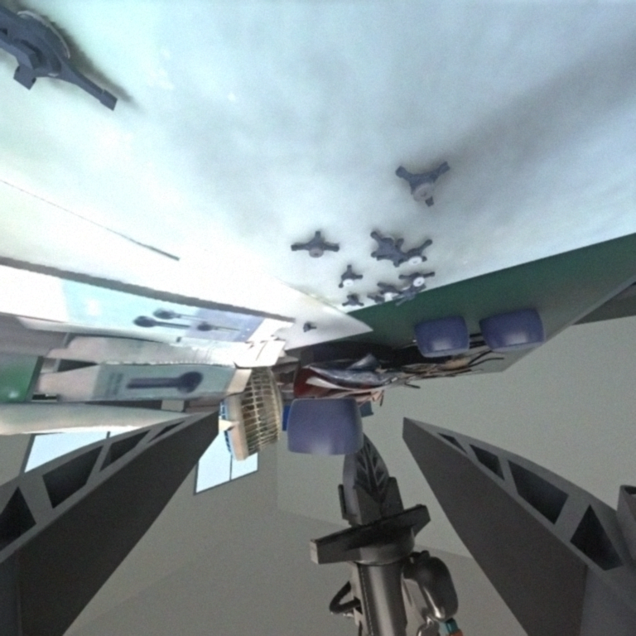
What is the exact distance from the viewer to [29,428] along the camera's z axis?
301 millimetres

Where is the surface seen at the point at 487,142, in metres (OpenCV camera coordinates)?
(0.086, -0.089, 0.117)

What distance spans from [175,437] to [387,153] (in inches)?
6.21

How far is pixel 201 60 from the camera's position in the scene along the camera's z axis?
0.272 feet

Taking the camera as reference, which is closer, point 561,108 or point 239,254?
point 561,108

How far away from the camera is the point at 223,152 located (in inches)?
4.48

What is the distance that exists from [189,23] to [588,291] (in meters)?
0.50

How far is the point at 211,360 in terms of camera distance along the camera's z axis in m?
0.40

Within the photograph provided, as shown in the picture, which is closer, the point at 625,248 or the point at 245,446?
the point at 625,248

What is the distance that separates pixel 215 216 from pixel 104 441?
0.434ft

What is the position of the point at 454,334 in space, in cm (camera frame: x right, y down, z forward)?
(22.6, 2.7, 38.4)

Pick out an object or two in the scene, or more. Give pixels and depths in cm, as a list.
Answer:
- slate-blue housing [305, 436]: 24.8 cm
- flat carton [31, 298]: 20.1 cm

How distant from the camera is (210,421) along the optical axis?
10.2 cm

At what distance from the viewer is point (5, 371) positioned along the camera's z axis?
16.77 inches

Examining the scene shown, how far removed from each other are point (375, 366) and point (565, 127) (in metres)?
0.47

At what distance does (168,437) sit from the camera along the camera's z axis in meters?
0.08

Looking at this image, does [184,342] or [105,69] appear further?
[184,342]

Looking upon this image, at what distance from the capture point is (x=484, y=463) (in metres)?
0.07
